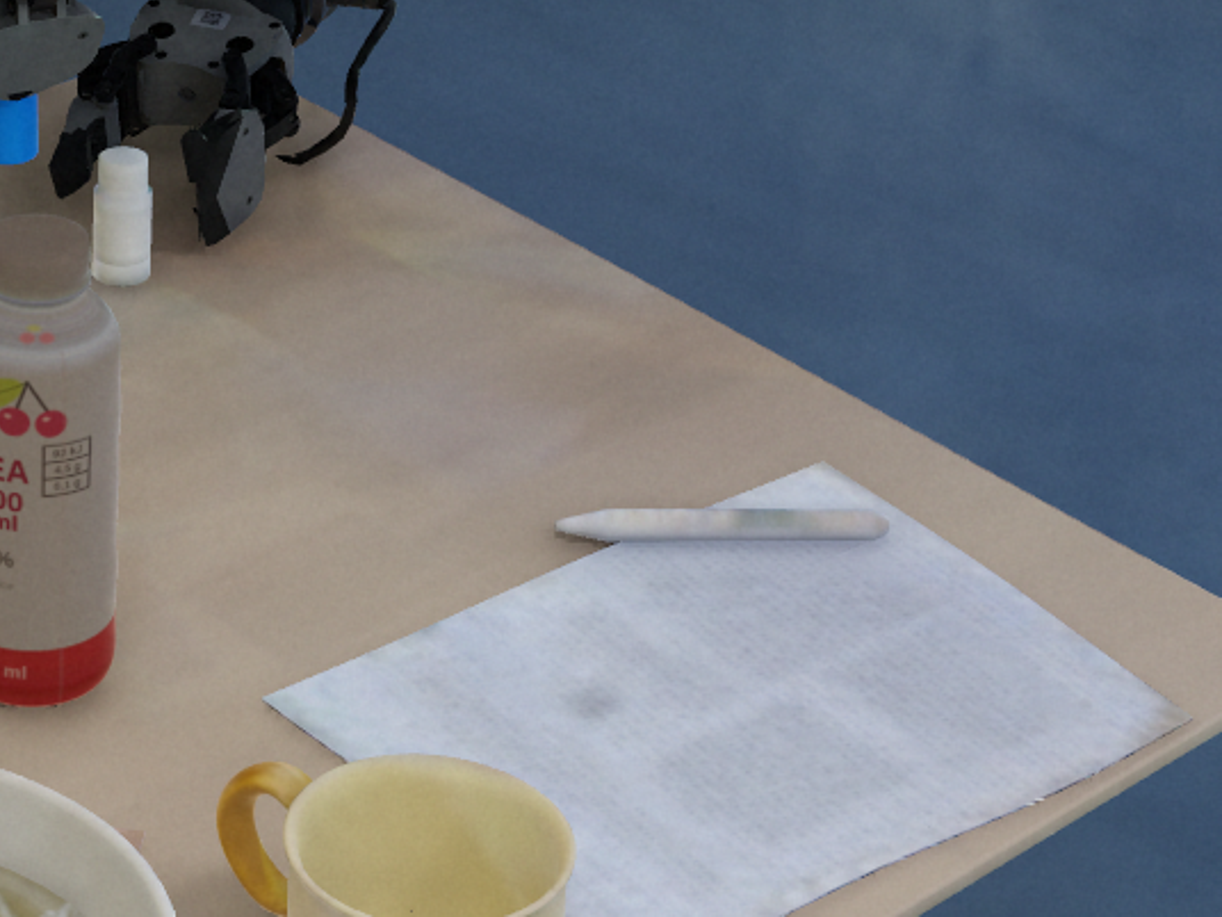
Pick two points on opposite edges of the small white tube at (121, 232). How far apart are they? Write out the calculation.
Actual size ≈ 6.3 cm
Edges: (120, 285), (124, 146)
Size in the image = √((124 − 120)² + (285 − 146)²) = 139 px
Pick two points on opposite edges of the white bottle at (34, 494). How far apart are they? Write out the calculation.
Actual size ≈ 18.8 cm
Edges: (34, 214), (34, 707)
Size in the image = 707 − 214 = 493 px
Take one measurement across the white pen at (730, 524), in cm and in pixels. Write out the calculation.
Actual size ≈ 13.7 cm
Edges: (554, 524), (888, 524)
Size in the image = 888 − 554 = 334 px
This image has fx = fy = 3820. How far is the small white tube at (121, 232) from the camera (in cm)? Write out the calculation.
Depth = focal length × actual size / size in the image = 3820 × 6.3 / 139 = 173.1 cm
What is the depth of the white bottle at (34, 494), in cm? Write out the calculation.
Depth = focal length × actual size / size in the image = 3820 × 18.8 / 493 = 145.7 cm
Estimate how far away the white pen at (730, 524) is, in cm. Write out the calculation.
Depth = focal length × actual size / size in the image = 3820 × 13.7 / 334 = 156.7 cm
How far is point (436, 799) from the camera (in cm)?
126.7
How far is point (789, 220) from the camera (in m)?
3.426
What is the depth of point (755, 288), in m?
3.310
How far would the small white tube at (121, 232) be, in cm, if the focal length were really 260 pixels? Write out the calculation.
Depth = focal length × actual size / size in the image = 260 × 6.3 / 139 = 11.8 cm
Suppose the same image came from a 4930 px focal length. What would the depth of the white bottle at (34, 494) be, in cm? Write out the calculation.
Depth = focal length × actual size / size in the image = 4930 × 18.8 / 493 = 188.0 cm
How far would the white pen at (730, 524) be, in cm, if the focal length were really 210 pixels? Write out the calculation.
Depth = focal length × actual size / size in the image = 210 × 13.7 / 334 = 8.6 cm
